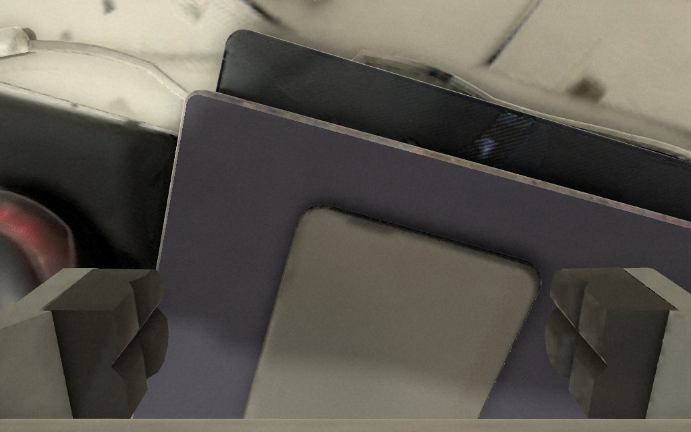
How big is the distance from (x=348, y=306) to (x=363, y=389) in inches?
1.05

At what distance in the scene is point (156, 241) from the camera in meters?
0.159

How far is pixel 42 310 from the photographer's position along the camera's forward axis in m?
0.066

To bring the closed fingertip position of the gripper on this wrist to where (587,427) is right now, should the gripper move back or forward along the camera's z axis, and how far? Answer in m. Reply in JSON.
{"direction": "back", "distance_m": 0.054}

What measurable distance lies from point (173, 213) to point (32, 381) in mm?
68

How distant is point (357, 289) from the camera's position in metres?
0.132

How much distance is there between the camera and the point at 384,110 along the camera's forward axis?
0.132m

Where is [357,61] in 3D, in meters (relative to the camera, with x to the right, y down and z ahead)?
(0.003, -0.044, 0.140)

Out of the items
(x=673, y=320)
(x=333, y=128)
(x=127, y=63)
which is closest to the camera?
(x=673, y=320)

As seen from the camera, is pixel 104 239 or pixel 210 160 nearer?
pixel 210 160

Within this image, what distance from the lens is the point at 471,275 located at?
0.130 m

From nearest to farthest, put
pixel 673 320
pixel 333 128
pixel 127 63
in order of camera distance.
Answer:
pixel 673 320 → pixel 333 128 → pixel 127 63

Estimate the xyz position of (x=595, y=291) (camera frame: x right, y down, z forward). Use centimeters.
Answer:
(3.6, 1.1, 7.2)

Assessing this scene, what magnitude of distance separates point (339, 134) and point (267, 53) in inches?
1.16

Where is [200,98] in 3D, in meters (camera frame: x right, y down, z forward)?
(-0.035, -0.028, 0.120)

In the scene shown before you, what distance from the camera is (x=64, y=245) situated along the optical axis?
14.5 centimetres

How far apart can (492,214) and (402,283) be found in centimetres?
2.9

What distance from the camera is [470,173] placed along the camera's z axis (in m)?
0.124

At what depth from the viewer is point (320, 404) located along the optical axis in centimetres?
14.4

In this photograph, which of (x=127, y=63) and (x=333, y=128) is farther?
(x=127, y=63)

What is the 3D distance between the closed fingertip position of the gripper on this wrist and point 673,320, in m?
0.047

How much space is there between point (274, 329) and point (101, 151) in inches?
2.99

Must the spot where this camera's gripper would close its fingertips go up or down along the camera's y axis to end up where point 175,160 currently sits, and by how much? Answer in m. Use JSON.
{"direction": "up", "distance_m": 0.029}

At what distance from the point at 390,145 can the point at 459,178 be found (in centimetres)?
1.9

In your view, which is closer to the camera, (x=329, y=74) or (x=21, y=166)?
(x=329, y=74)

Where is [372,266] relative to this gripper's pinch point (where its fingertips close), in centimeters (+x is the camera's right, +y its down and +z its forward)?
(0.5, -0.2, 4.3)

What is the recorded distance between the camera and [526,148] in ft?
0.441
